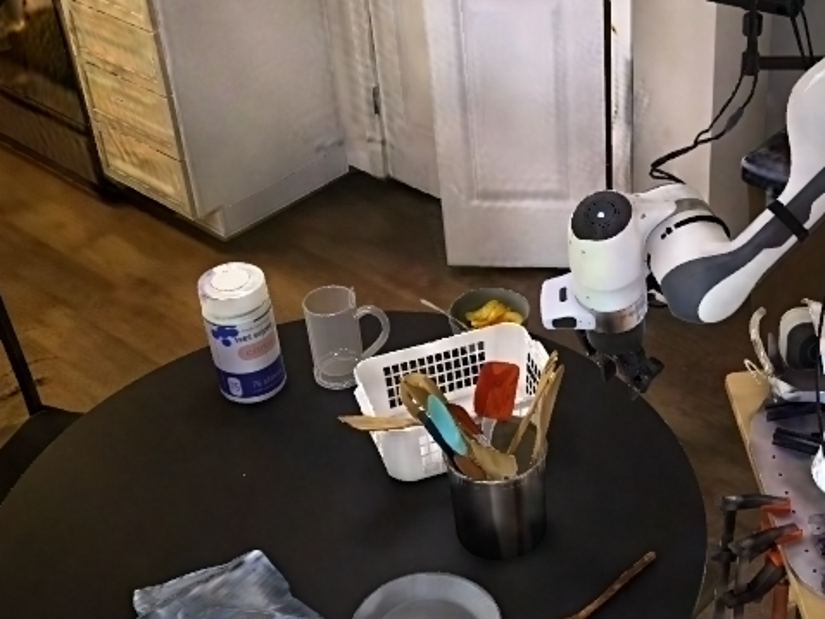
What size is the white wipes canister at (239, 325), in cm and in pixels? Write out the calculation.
Real span ≈ 23.1 cm
Opposite edges: (227, 263), (255, 401)
Apparent span = sqrt((255 - 227)^2 + (401 - 263)^2) = 141 px
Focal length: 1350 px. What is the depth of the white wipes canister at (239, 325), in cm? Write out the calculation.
Depth = focal length * real span / apparent span = 1350 * 23.1 / 141 = 221.2 cm
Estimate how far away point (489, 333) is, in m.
2.155
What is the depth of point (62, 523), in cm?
201.7
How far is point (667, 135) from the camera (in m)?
3.370
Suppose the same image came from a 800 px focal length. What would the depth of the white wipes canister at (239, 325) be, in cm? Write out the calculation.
Depth = focal length * real span / apparent span = 800 * 23.1 / 141 = 131.1 cm
